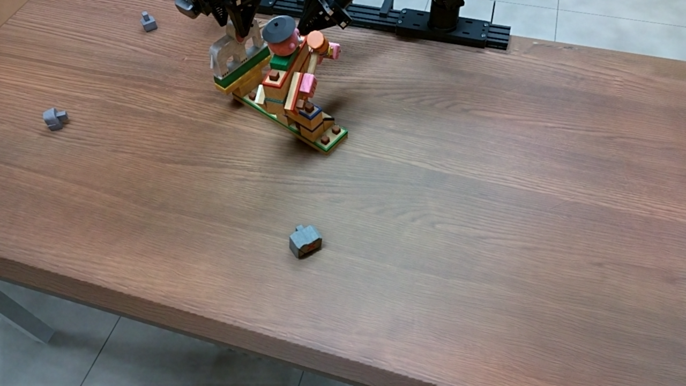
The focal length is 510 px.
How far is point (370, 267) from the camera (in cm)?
81.4
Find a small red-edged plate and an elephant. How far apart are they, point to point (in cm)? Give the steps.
Small red-edged plate: pixel (295, 96), depth ≈ 81.7 cm
Elephant: pixel (218, 56), depth ≈ 92.3 cm
Offset across the image ≈ 17.5 cm
Depth offset = 92.3 - 81.7 = 10.6 cm
Total distance = √(offset across the image² + depth offset²) = √(17.5² + 10.6²) = 20.5 cm
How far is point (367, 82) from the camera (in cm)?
106.6
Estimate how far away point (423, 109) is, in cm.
101.4
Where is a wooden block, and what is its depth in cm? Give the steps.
Location: (246, 89)
Opposite edges: (236, 95), (262, 75)
Span in pixels = √((262 - 236)² + (95 - 75)²) = 33 px
Actual span ≈ 6.6 cm
Distance from the camera = focal length · actual span / span in pixels = 510 · 6.6 / 33 = 102.0 cm
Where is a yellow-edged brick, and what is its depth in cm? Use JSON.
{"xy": [231, 87], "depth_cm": 98.3}
